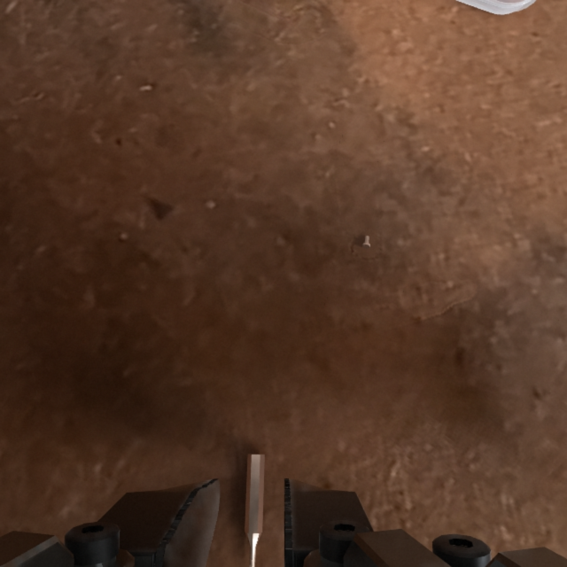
**How much extra distance from the camera does point (x=159, y=197) have compared with point (x=240, y=552) (cm)? Tell me briefly.**
Along the optical axis, point (x=159, y=197) is offset behind point (x=240, y=552) by 2.8cm.

**distance camera point (x=417, y=492)
In cm, please. Tell me briefly.**
The distance from the camera to point (x=417, y=492) is 13.5cm.

**Check whether the distance from the camera to point (x=345, y=475) exceeds 30cm. Write 1 for yes and 0 for no.**
0

**What's the camera-distance offset of point (x=471, y=122) beyond point (x=235, y=364) (cm)? Tell me briefly.**
The range offset of point (x=471, y=122) beyond point (x=235, y=364) is 2.2cm.

**How far from the camera would you say point (x=94, y=93) is (cm)? Tell me briefly.**
The camera sees point (x=94, y=93) at a depth of 17.0cm.

